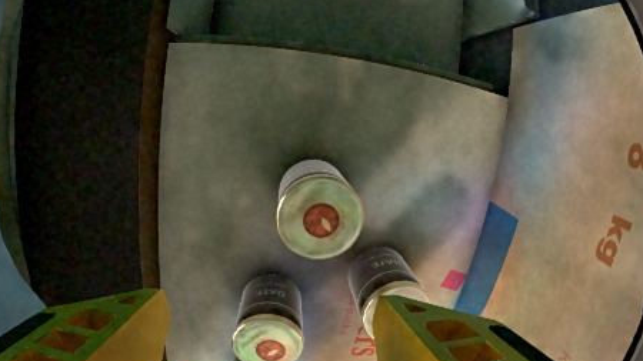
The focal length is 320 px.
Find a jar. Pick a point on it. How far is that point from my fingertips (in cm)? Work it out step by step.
Where the fingertips would meet: pixel (268, 307), depth: about 9.4 cm
Jar: pixel (327, 224), depth: about 17.6 cm
Forward = object depth - fingertip depth = 17.6 - 9.4 = 8.2 cm
Right of the fingertips: about 3.0 cm
Down from the fingertips: about -1.9 cm
Distance = sqrt(forward^2 + right^2 + down^2) = sqrt(8.2^2 + 3.0^2 + (-1.9)^2) = 8.9 cm
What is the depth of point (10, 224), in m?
0.199
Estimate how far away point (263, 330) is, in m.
0.197
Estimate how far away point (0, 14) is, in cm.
7.7
